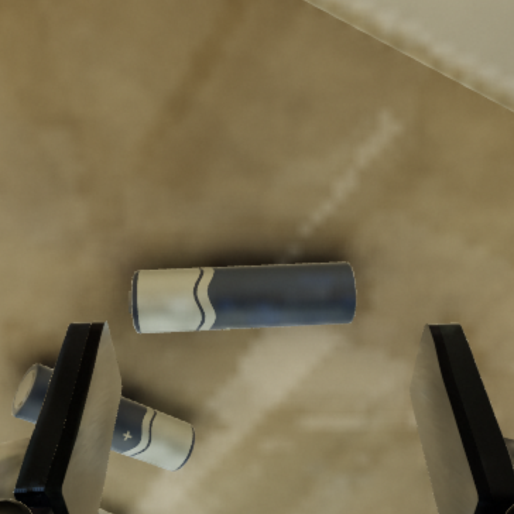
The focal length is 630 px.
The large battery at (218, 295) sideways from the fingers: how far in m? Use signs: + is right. -0.010
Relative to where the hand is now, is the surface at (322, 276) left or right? right
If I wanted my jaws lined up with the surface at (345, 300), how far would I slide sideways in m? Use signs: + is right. +0.018
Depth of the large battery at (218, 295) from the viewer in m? 0.135
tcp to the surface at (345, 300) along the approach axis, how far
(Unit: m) 0.009
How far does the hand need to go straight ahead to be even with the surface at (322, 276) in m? 0.013
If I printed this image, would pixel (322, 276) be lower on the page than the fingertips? no
